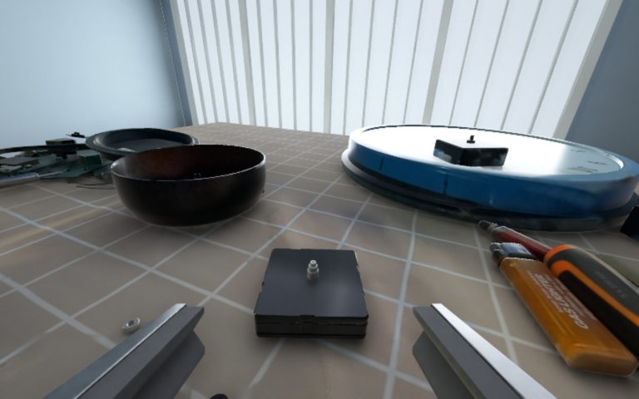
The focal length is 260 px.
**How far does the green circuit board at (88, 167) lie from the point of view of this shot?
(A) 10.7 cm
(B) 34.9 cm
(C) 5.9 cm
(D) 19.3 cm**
B

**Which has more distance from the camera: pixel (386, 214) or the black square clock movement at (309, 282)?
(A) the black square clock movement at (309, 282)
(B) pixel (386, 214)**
B

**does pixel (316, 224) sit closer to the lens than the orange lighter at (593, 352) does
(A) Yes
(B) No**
B

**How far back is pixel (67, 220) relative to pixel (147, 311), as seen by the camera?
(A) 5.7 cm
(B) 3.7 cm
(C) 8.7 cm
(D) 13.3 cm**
C

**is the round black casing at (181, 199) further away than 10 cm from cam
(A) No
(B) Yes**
B

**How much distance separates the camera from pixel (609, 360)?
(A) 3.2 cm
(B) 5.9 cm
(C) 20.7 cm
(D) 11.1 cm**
D

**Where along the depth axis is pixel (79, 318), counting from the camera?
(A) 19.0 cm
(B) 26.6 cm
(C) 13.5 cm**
C

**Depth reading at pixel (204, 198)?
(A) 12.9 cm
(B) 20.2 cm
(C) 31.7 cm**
B

